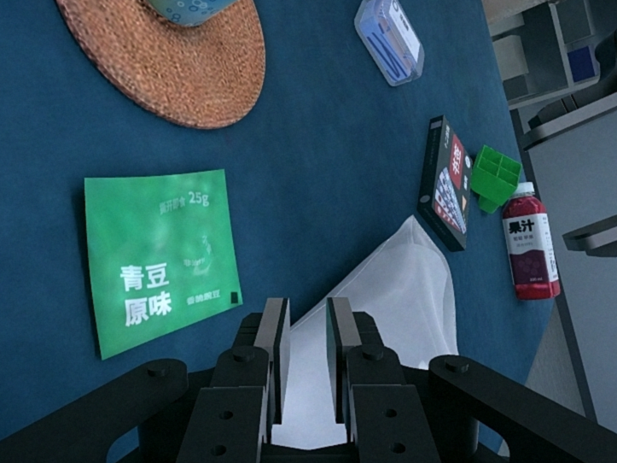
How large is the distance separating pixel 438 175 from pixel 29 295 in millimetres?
443

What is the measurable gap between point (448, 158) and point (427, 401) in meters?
0.52

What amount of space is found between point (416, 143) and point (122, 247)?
407 millimetres

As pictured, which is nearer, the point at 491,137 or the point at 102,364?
the point at 102,364

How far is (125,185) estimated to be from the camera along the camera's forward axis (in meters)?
0.25

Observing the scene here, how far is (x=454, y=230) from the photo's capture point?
0.56 metres

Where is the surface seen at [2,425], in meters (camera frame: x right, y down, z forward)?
(-0.128, 0.081, 0.203)

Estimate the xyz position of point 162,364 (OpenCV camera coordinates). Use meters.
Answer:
(-0.033, 0.030, 0.108)

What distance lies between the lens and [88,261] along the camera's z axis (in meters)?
0.24

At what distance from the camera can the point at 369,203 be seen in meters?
0.46

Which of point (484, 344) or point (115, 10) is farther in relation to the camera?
point (484, 344)

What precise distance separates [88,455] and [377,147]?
43.8cm

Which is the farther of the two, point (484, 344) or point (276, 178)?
point (484, 344)

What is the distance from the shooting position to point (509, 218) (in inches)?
30.02

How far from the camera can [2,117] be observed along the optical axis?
22.1 centimetres

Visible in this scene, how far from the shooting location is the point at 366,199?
45.9cm

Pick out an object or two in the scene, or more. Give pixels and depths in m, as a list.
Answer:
- green flat packet (182, 238): 0.276 m
- red juice bottle (521, 213): 0.750 m
- clear plastic case (387, 5): 0.483 m

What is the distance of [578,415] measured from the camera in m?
0.09
